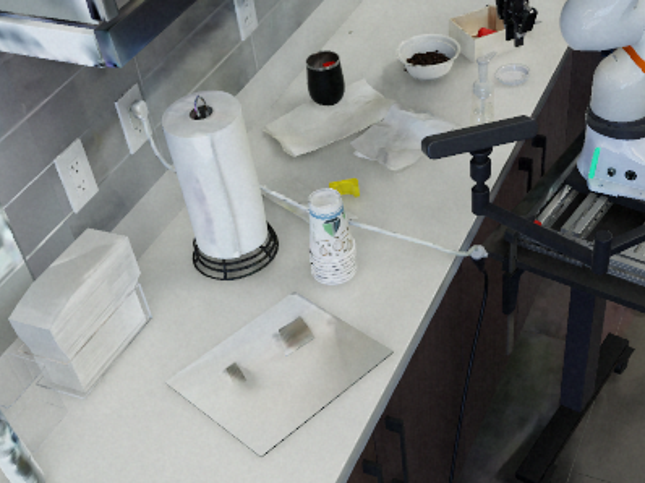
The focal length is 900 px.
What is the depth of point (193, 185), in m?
1.60
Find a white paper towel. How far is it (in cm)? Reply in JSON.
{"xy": [299, 132], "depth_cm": 207.0}
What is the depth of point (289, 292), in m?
1.70
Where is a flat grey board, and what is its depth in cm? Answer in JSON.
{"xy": [284, 352], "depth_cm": 158.0}
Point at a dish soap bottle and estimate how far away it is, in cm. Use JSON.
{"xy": [21, 464], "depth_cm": 136.8}
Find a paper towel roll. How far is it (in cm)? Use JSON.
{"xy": [214, 146], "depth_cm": 153.9}
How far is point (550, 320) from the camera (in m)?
2.75
